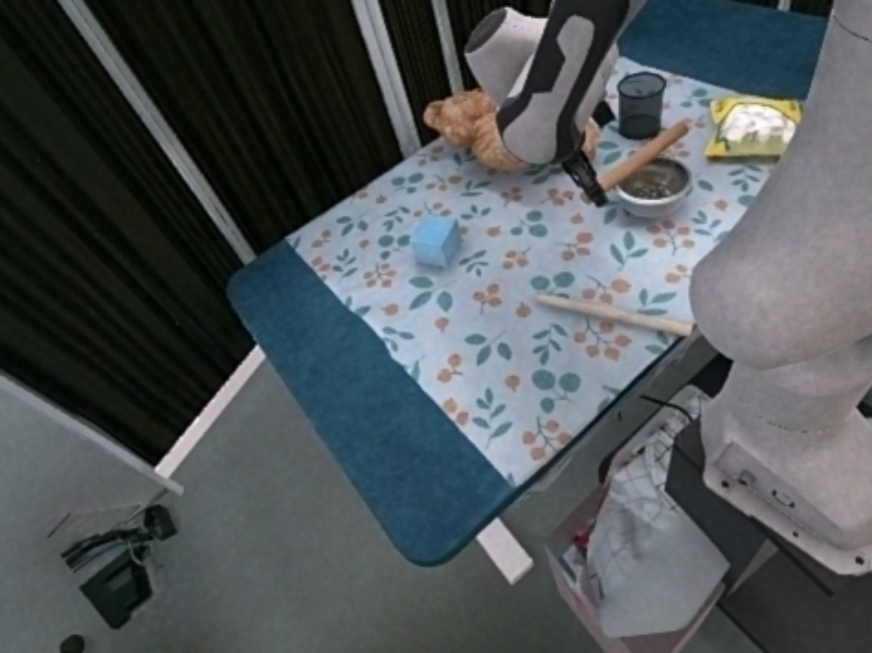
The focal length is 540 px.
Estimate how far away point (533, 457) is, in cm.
72.1
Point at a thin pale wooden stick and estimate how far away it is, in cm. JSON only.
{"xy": [626, 316], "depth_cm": 81.2}
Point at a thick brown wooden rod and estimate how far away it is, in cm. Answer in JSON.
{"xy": [663, 140], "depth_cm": 95.3}
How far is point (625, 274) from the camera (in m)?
0.887
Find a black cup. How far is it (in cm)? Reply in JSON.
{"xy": [643, 112], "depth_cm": 105.0}
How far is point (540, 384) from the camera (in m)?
0.790
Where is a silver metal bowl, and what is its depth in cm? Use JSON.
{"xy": [650, 175], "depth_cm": 99.0}
